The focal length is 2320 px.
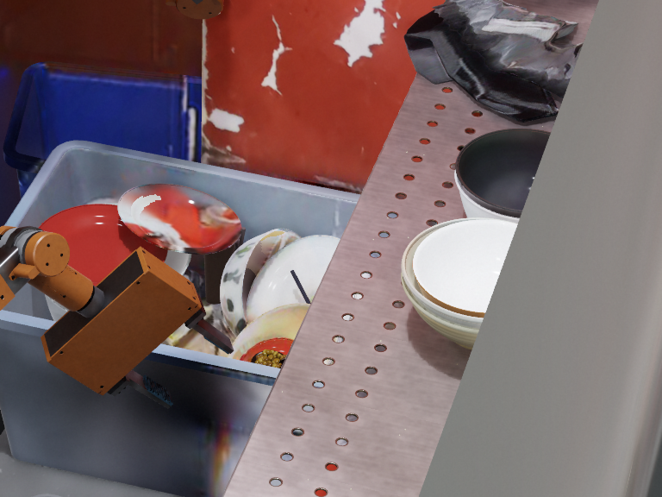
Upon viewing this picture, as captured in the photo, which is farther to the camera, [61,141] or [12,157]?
[61,141]

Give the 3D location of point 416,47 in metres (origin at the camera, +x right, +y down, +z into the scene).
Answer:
(0.102, -0.238, 2.753)

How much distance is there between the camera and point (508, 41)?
2730 millimetres

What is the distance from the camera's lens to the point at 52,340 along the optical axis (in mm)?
2554

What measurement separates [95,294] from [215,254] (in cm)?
80.5

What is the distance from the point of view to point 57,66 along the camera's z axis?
3701 mm

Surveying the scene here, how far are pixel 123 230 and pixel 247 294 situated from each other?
20.4 centimetres

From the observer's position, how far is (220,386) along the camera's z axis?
3040mm

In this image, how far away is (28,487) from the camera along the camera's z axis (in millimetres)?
3218

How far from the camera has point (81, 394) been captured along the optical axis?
3127mm

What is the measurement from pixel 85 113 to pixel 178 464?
0.788m

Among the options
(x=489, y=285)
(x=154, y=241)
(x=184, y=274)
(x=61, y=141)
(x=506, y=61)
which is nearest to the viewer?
(x=489, y=285)

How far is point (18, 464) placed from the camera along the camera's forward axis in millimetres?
3253

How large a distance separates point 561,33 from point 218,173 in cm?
73.1

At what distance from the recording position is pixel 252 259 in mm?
3337

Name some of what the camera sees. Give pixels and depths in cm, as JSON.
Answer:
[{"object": "black plastic bags", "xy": [515, 66], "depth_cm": 270.7}, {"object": "shiny plate", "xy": [180, 206], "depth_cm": 332.1}]

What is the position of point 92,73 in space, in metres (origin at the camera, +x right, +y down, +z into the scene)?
(-0.380, -0.278, 3.694)

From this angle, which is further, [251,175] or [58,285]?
[251,175]
